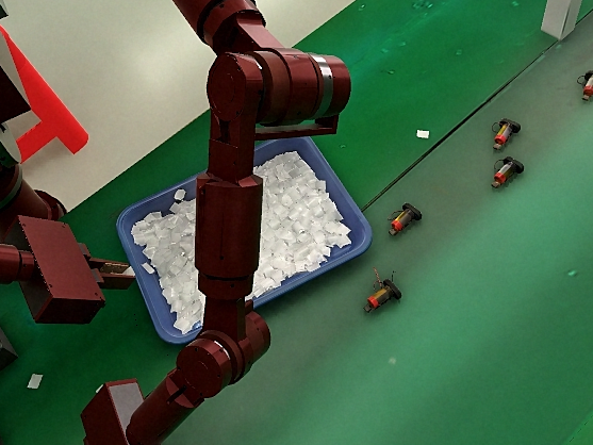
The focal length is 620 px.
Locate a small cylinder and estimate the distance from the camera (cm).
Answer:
(404, 218), 92.5 cm

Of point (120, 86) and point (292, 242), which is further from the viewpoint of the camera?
point (120, 86)

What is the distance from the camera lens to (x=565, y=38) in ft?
3.59

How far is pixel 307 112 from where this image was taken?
1.996 ft

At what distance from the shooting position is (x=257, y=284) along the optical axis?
2.948 ft

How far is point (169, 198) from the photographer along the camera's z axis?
38.55 inches

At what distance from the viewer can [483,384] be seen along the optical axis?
0.81 metres

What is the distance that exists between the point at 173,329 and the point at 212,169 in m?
0.35

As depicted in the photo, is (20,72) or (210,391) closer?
(210,391)

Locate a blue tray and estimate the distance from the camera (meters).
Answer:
(324,170), 0.968 meters

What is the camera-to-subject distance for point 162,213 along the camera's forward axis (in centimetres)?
98.8

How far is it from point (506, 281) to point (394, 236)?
16.8 centimetres

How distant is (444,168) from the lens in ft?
3.24

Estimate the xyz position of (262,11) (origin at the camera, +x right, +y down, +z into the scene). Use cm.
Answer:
(-12.9, -79.9, 230.7)

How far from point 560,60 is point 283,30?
1345 millimetres

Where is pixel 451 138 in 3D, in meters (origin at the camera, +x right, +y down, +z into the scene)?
(0.253, -0.137, 1.015)

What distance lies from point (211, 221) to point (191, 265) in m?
0.35

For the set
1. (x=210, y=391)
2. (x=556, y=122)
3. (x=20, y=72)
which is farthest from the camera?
(x=20, y=72)

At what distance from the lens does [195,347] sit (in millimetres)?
622
